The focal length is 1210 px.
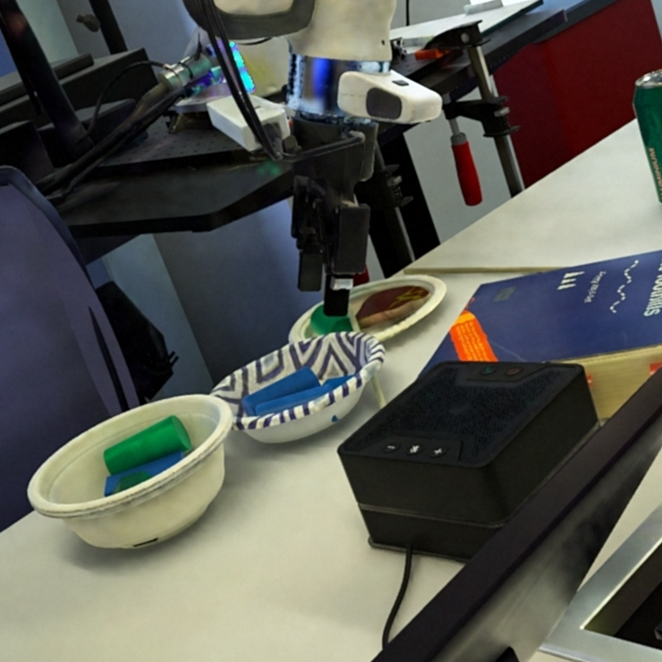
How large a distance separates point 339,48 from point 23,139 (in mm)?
564

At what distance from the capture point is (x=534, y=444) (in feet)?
2.252

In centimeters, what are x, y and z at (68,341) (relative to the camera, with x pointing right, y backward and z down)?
(-25.8, -119.9, 1.0)

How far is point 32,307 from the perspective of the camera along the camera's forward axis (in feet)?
3.921

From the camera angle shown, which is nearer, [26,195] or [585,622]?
[585,622]

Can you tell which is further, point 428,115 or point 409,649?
point 428,115

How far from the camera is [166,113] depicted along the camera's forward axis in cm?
151.8

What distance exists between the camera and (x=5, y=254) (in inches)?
46.90

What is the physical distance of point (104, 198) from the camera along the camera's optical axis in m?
1.350

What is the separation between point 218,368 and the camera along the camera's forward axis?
2946 mm

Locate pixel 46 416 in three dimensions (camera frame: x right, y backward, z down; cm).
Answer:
(-27.6, -118.4, 8.3)

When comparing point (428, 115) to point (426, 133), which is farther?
point (426, 133)

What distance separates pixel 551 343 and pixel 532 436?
0.513 feet

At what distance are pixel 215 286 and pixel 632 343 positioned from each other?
205.6cm

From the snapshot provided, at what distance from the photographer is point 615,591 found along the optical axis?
2.058 feet

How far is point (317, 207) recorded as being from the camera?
1.048 m

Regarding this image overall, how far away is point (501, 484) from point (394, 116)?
1.370 feet
